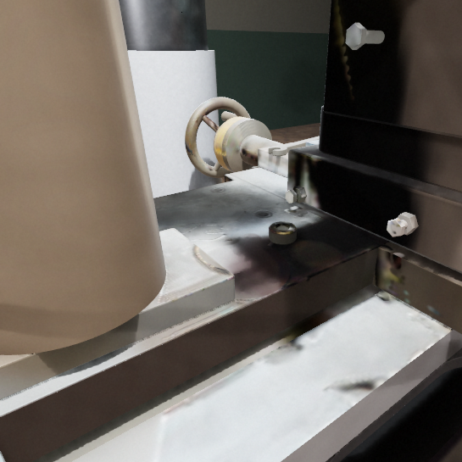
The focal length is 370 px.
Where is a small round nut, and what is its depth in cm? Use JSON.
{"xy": [286, 231], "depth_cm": 24.5}
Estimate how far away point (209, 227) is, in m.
0.270
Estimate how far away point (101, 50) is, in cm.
12.4
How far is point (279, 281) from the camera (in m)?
0.209
